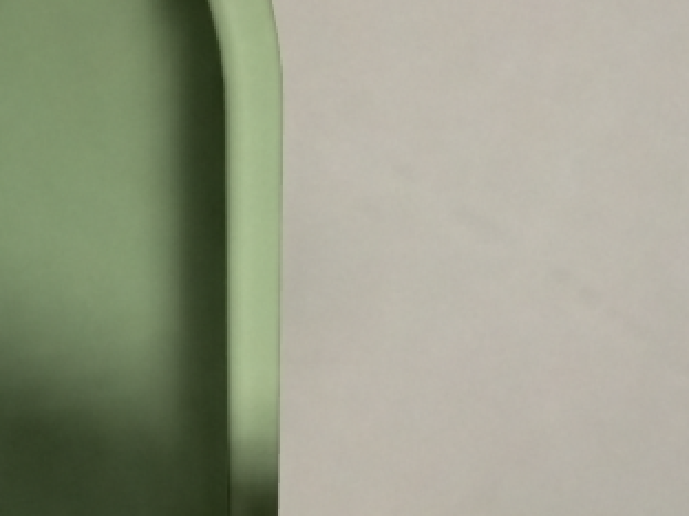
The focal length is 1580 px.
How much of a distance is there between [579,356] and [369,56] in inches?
3.67

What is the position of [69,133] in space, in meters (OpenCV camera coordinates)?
(-0.031, -0.014, 0.176)

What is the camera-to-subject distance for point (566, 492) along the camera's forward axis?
1.335ft

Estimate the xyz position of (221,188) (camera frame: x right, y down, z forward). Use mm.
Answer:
(-13, -7, 169)

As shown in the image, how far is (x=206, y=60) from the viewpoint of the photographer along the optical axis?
0.16 meters

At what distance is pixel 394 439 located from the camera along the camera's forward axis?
0.40m

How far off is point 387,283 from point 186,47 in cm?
21.9

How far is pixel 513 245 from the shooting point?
37.6cm

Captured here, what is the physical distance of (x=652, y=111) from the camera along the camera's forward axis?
1.193ft

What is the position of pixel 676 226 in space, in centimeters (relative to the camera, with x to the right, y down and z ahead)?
(7.8, -0.7, 37.6)

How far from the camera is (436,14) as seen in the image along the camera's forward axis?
352 mm

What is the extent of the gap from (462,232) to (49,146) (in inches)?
8.09

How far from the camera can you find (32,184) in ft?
0.60

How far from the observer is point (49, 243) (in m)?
0.18

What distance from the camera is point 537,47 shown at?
14.01 inches

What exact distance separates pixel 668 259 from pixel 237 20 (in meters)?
0.25
